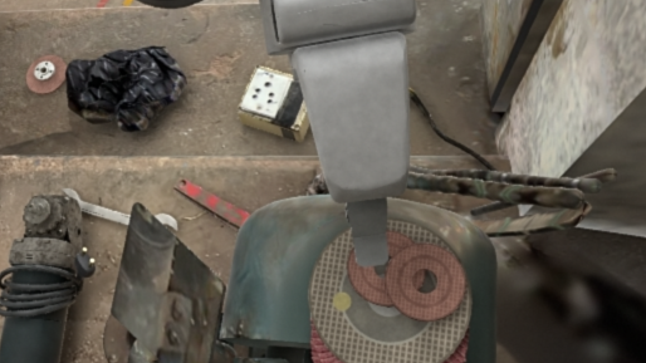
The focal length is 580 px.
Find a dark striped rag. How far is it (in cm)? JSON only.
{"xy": [153, 77], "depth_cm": 76.7}
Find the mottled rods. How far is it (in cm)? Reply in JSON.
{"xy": [519, 194], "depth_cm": 41.4}
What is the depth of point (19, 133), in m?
0.83
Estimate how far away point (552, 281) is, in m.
0.62
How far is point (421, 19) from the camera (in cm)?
79.1
